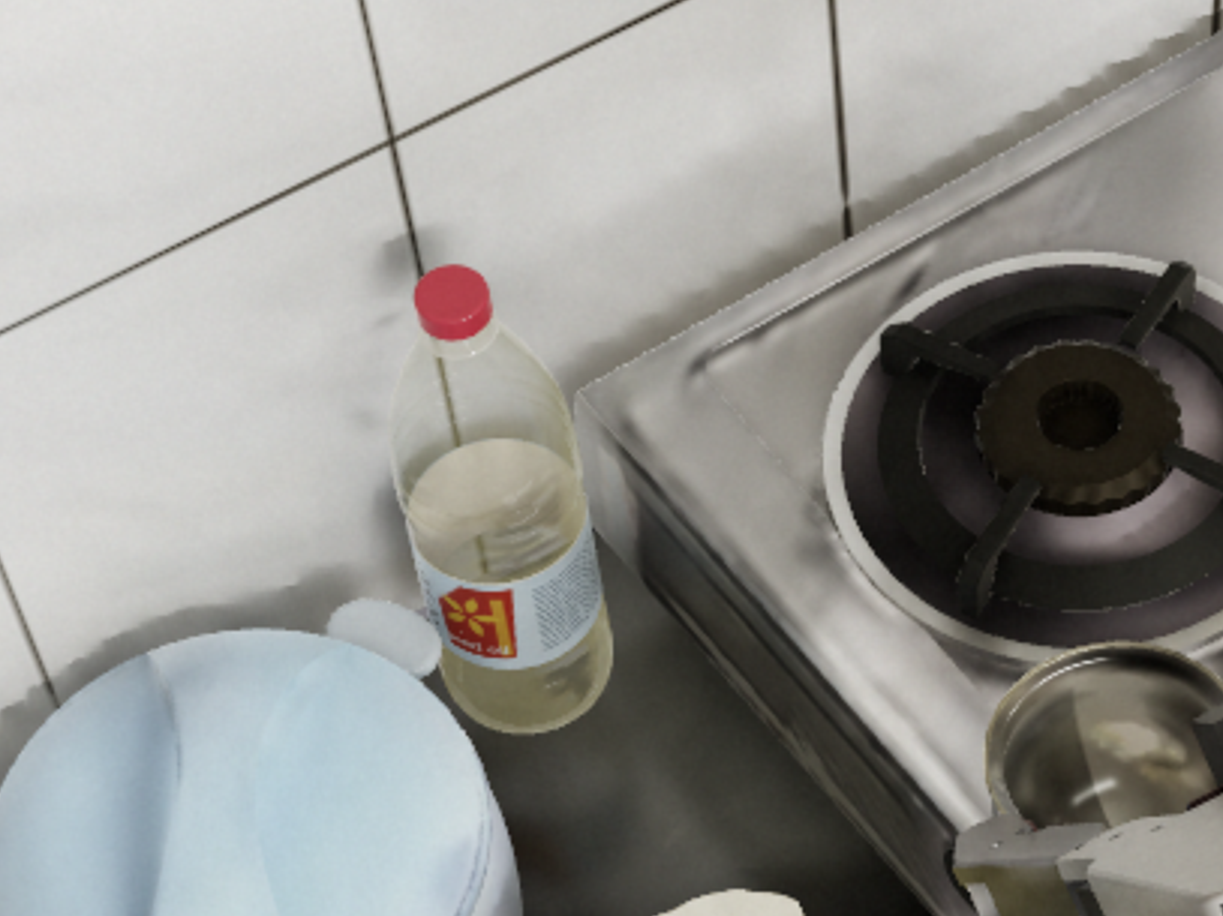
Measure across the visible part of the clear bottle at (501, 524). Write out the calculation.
True size ≈ 7.6 cm
Endpoints: (409, 543), (588, 507)
Size in pixels = √((588 − 409)² + (543 − 507)²) = 183 px
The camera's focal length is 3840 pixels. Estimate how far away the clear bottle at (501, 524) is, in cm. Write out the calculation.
Depth = focal length × true size ÷ size in pixels = 3840 × 7.6 ÷ 183 = 159.5 cm
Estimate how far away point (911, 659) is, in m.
1.546
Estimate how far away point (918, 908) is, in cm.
164.9
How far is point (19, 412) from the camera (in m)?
1.474
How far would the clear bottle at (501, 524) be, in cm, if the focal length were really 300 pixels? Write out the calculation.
Depth = focal length × true size ÷ size in pixels = 300 × 7.6 ÷ 183 = 12.5 cm
